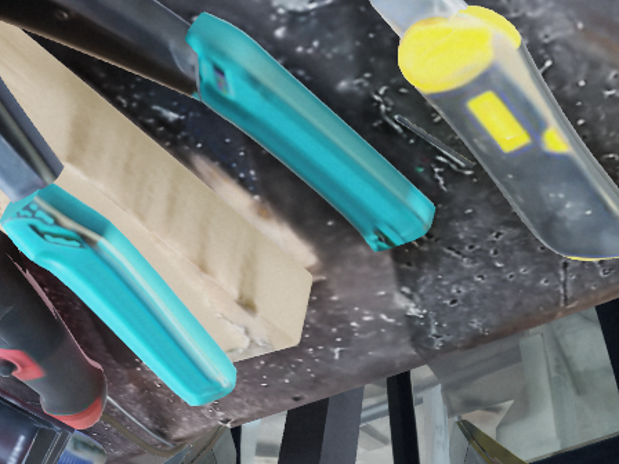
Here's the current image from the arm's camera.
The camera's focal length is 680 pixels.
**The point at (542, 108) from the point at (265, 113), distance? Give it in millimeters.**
roughly 94 mm

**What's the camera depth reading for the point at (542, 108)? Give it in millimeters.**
roughly 217 mm

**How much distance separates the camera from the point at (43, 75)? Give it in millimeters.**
roughly 243 mm

